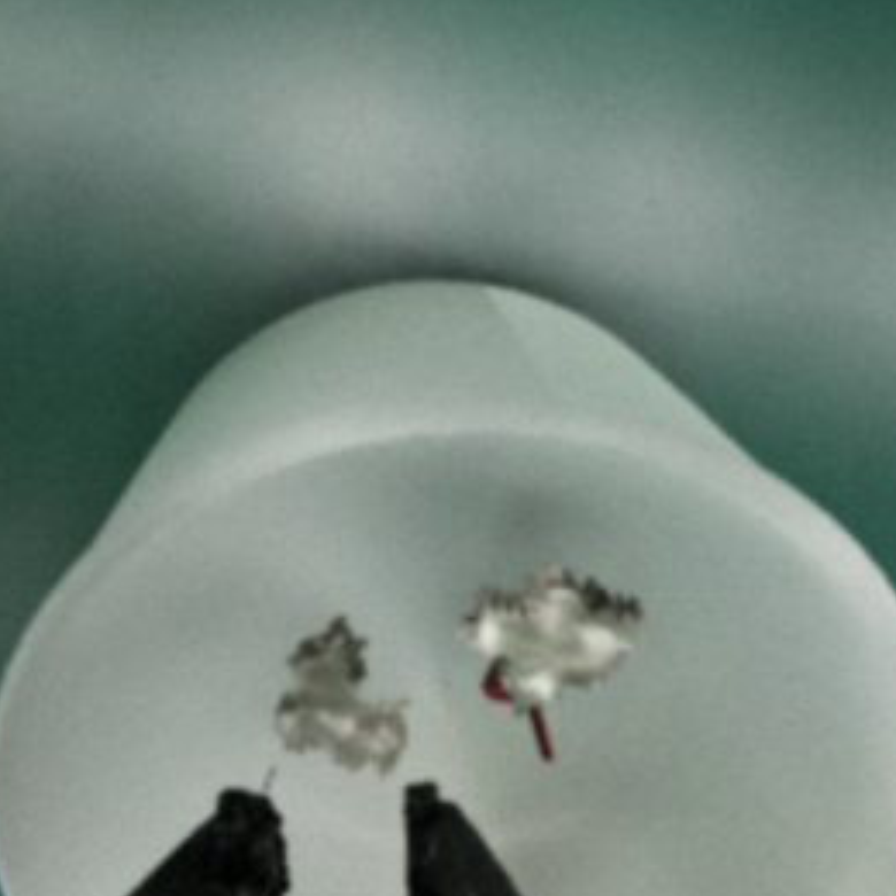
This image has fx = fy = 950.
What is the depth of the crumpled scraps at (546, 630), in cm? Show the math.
Physical span ≈ 1.7 cm
Edge pixels: (490, 656), (623, 597)
Apparent span = sqrt((623 - 490)^2 + (656 - 597)^2) = 145 px
Distance = focal length * physical span / apparent span = 950 * 1.7 / 145 = 11.1 cm
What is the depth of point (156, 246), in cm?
12.4
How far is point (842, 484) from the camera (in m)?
0.140
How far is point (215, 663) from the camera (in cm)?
10.8
